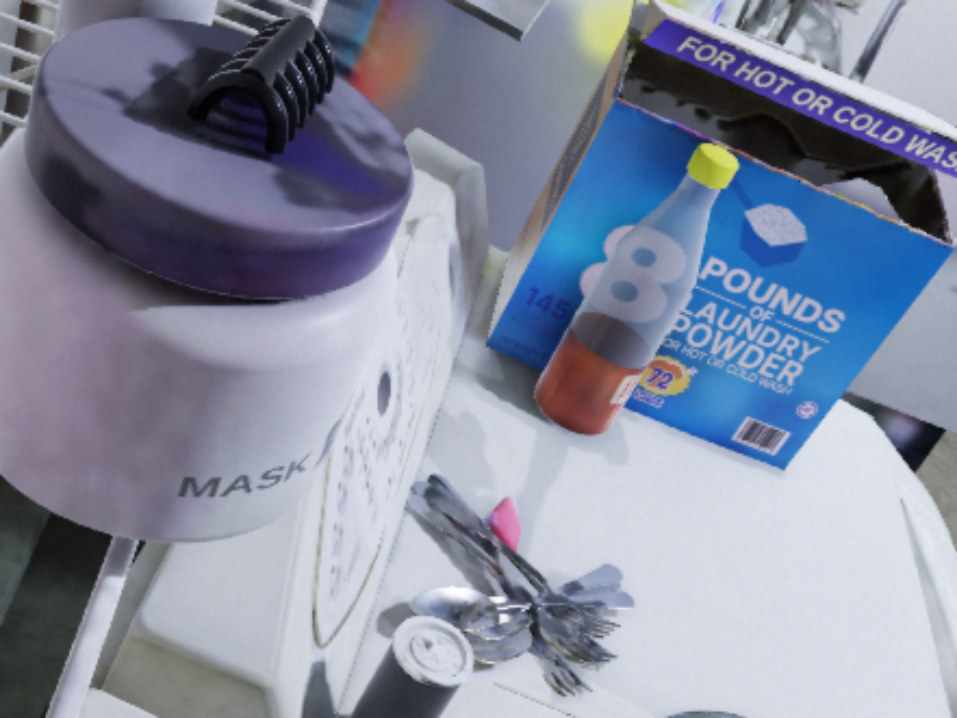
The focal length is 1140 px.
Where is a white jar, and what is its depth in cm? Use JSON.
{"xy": [109, 445], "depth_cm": 25.0}
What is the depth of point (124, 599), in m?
0.644
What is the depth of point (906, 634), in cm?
87.9
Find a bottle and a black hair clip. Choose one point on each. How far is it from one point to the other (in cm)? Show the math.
Bottle: at (652, 302), depth ≈ 84.4 cm
Black hair clip: at (294, 68), depth ≈ 25.1 cm
Offset in the image plane ≈ 20.9 cm
Depth offset = 84.4 − 25.1 = 59.3 cm
Total distance = √(offset in the image plane² + depth offset²) = √(20.9² + 59.3²) = 62.9 cm
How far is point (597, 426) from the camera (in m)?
0.920
